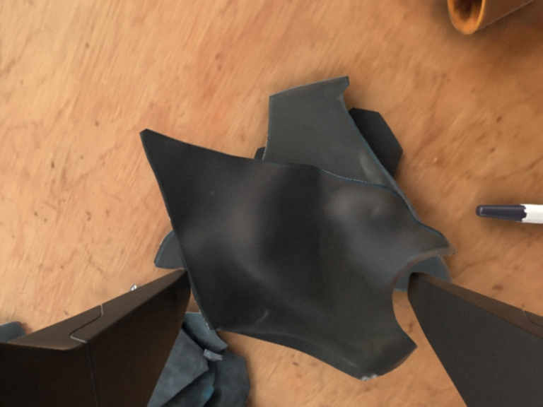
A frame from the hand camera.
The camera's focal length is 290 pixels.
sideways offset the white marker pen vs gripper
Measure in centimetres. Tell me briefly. 10.1 centimetres right, roughly.
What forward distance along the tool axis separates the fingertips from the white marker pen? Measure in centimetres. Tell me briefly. Around 2.1 centimetres forward.
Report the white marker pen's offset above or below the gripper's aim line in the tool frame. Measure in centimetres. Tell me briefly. 2.2 centimetres up in the wrist view.
